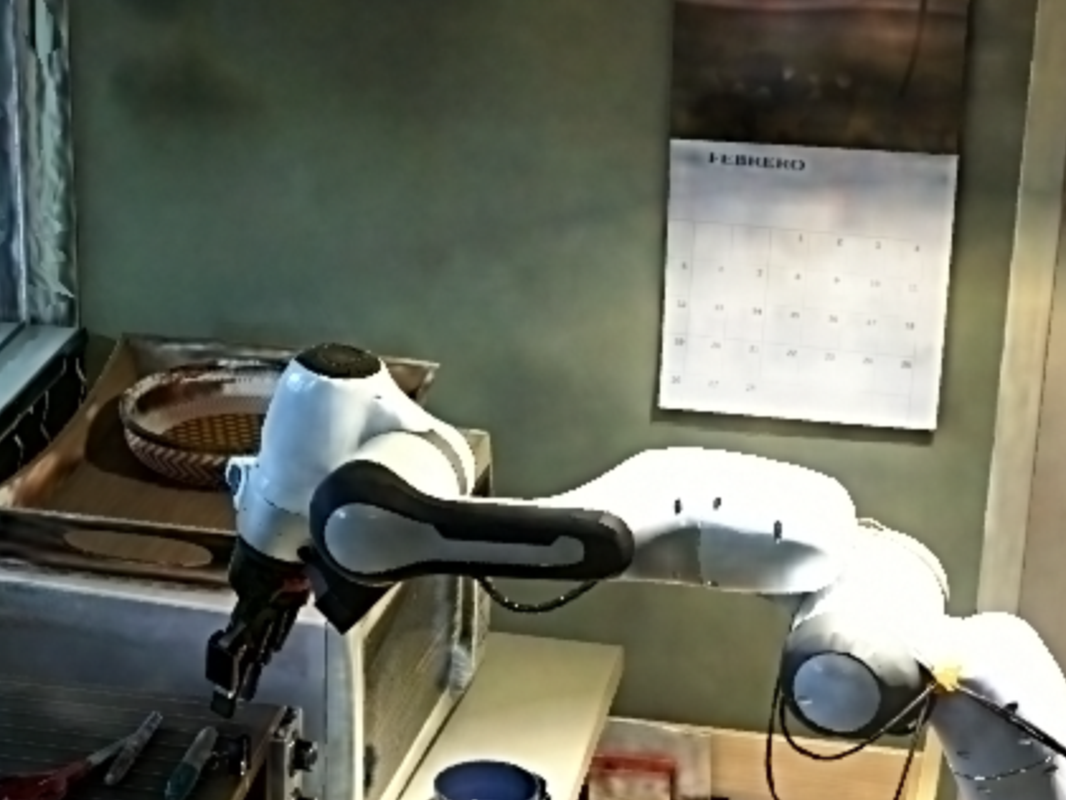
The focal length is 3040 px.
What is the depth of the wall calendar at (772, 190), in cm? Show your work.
Actual size ≈ 30.3 cm
Edge pixels: (667, 185), (954, 201)
Apparent size = sqrt((954 - 667)^2 + (201 - 185)^2) = 287 px
Distance = focal length * actual size / apparent size = 3040 * 30.3 / 287 = 320.9 cm
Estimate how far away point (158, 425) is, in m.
3.246
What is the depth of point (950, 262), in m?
3.234
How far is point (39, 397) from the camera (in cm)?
336.5
